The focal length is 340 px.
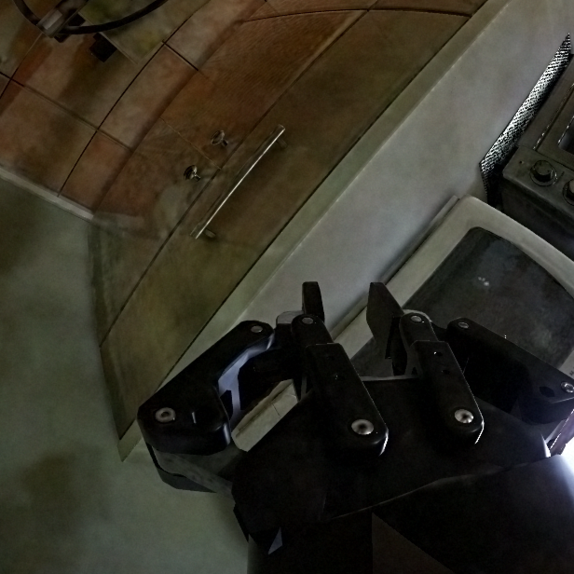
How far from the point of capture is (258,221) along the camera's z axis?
0.41m

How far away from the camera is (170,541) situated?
366mm

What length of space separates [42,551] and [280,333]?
1.346 feet

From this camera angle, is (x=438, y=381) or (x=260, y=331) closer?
(x=438, y=381)

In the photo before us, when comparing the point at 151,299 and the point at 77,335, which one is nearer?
the point at 151,299

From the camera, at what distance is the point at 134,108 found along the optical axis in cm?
91.7

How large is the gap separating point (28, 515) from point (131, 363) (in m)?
0.29

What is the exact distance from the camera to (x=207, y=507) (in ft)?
1.54

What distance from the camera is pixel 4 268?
535 mm

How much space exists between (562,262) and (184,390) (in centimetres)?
43.3

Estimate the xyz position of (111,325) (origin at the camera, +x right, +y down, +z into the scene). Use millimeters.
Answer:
(-341, 75, 589)

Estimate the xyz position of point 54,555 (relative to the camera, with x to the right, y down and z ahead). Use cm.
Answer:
(-26.8, 31.0, 23.2)

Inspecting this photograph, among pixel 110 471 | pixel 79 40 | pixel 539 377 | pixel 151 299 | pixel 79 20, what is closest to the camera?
pixel 539 377

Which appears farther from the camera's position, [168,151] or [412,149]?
[168,151]

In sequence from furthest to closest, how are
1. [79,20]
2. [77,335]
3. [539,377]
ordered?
[77,335], [79,20], [539,377]

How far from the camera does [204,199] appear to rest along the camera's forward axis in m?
0.51

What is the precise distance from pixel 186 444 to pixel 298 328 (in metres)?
0.06

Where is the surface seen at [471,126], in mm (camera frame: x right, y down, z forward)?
(257, -224, 384)

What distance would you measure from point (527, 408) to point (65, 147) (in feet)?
4.00

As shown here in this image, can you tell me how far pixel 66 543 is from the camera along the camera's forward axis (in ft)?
0.84

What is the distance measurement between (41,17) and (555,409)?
1.25 meters

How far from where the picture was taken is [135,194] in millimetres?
740

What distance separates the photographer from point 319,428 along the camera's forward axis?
0.250 ft
